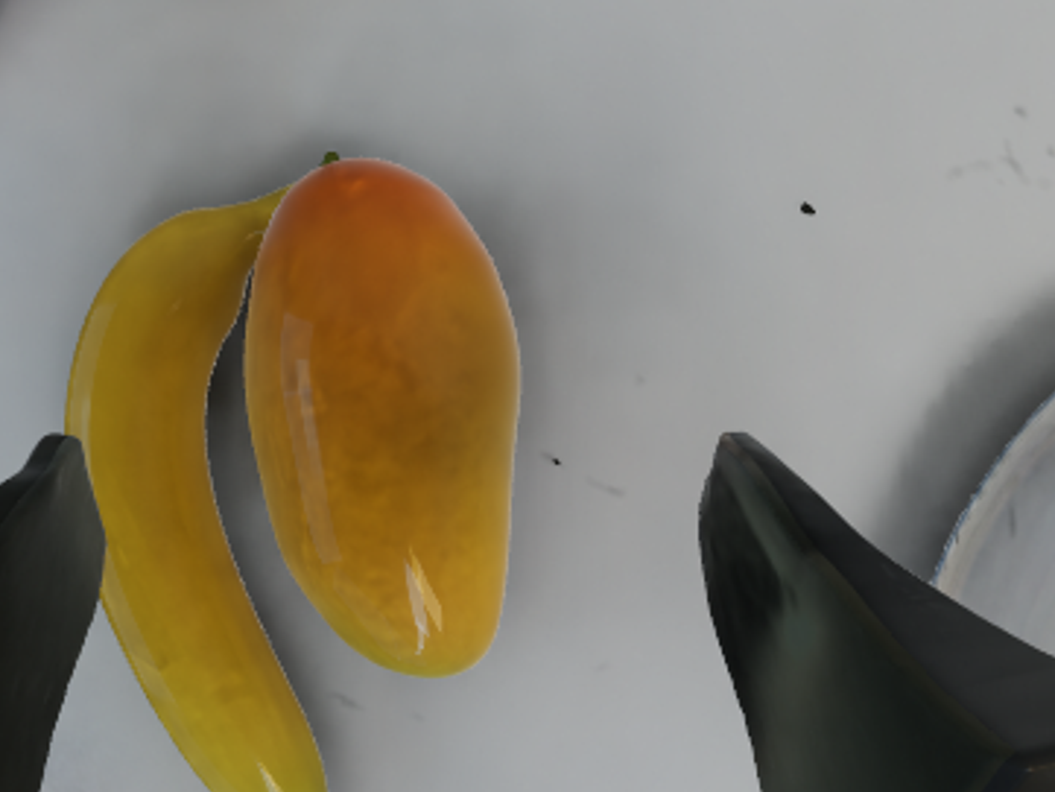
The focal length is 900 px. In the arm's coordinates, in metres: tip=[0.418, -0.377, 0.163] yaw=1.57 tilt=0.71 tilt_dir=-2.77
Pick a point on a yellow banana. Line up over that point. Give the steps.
Yellow banana: at (182, 574)
Spot straight below the gripper: (535, 474)
Gap right in the picture ~ -0.084 m
Gap up in the picture ~ -0.026 m
Picture right, in the arm's axes = (cos(yaw), sin(yaw)) = (cos(1.57), sin(1.57)) = (0.001, 1.000)
Picture up, in the arm's axes = (-sin(yaw), cos(yaw)) = (-1.000, 0.001)
Move = gap right * picture right + gap up * picture up = -0.084 * (0.001, 1.000) + (-0.026) * (-1.000, 0.001) = (0.026, -0.084) m
New position = tip + move = (0.418, -0.377) + (0.026, -0.084) = (0.444, -0.461) m
Distance to move = sqrt(0.026**2 + (-0.084)**2) = 0.088 m
Lined up to begin with (within 0.02 m)? 0.088 >= 0.02, so no
